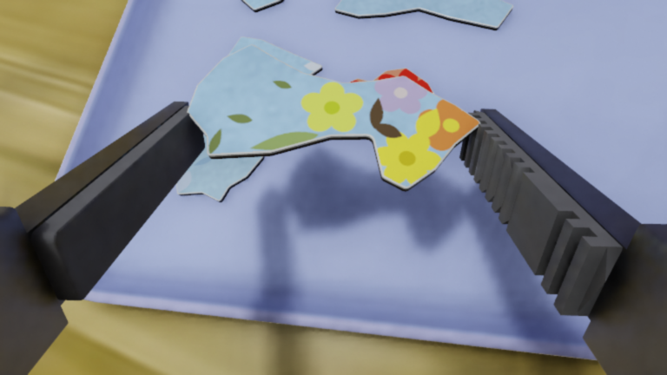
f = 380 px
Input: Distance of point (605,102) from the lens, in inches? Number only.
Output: 5.2
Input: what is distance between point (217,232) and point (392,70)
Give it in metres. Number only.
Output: 0.090
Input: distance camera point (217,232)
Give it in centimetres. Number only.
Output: 13.4
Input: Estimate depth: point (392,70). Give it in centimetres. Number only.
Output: 14.8
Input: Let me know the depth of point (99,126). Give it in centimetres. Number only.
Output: 15.2
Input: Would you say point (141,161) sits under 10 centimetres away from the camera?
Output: yes
